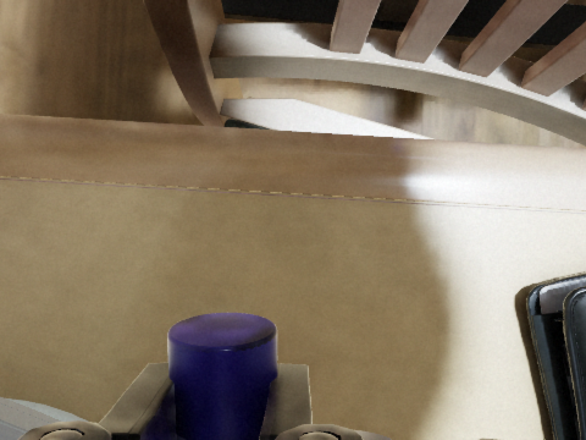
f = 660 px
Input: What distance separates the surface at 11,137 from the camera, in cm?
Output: approx. 24.7 cm
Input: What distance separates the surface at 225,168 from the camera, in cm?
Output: approx. 24.6 cm
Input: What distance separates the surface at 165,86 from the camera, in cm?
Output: approx. 101.9 cm
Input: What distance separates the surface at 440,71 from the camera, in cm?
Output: approx. 45.6 cm
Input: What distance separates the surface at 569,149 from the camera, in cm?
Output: approx. 25.5 cm
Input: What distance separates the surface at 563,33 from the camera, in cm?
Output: approx. 91.9 cm
